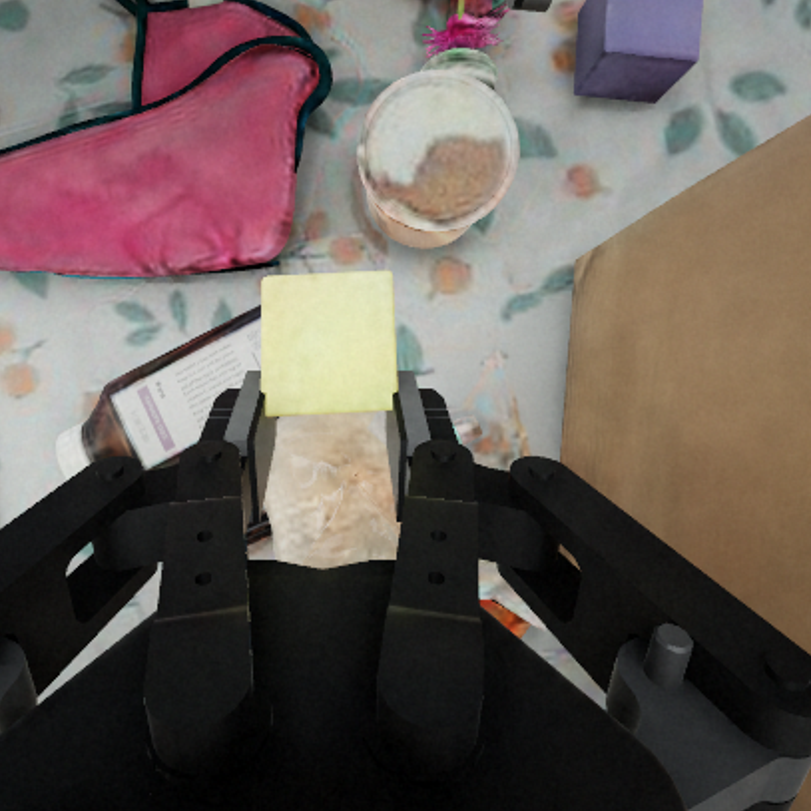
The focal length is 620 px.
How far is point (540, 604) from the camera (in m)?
0.116
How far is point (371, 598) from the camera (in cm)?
9.2
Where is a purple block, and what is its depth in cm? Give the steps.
Position in the image: (634, 2)
Endpoints: (578, 25), (700, 38)
Apparent size = √((700 - 578)² + (38 - 25)²) = 123 px
Physical size ≈ 6.8 cm
Distance from the camera = focal length × physical size / apparent size = 620 × 6.8 / 123 = 34.3 cm
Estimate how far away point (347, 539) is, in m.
0.270
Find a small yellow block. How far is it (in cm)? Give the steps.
Position in the image: (353, 313)
Endpoints: (325, 273), (330, 414)
Apparent size = √((330 - 325)² + (414 - 273)²) = 141 px
Physical size ≈ 3.5 cm
Distance from the camera = focal length × physical size / apparent size = 620 × 3.5 / 141 = 15.4 cm
